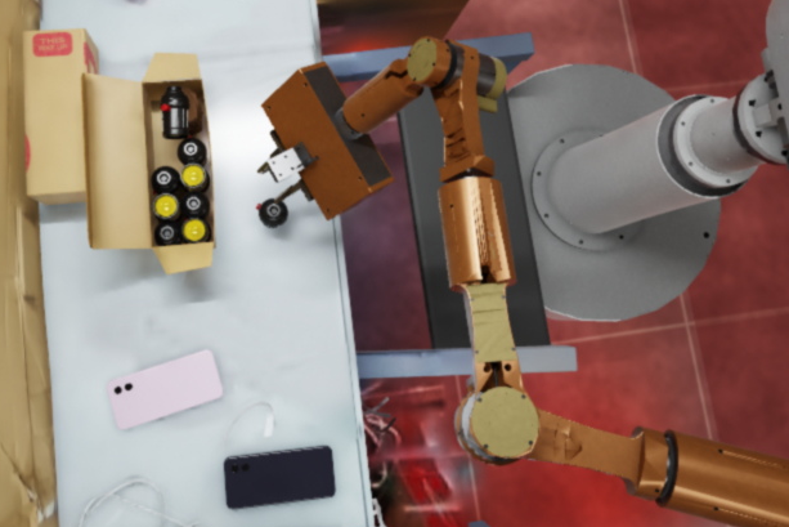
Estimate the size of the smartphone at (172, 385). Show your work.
Real size ≈ 14.4 cm
Edge pixels: (112, 406), (218, 371)
Size in the image = √((218 - 112)² + (406 - 371)²) = 112 px
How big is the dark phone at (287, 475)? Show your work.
Real size ≈ 14.2 cm
Edge pixels: (225, 483), (333, 470)
Size in the image = √((333 - 225)² + (483 - 470)²) = 109 px
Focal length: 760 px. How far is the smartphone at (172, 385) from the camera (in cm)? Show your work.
Distance = focal length × real size / size in the image = 760 × 14.4 / 112 = 97.7 cm
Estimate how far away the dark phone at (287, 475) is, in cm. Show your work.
Distance = focal length × real size / size in the image = 760 × 14.2 / 109 = 99.0 cm
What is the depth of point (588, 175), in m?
1.38
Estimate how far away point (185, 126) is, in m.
1.00
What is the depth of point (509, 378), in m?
0.64
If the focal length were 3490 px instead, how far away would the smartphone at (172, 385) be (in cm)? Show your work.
Distance = focal length × real size / size in the image = 3490 × 14.4 / 112 = 448.7 cm
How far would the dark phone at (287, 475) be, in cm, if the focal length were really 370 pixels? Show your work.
Distance = focal length × real size / size in the image = 370 × 14.2 / 109 = 48.2 cm
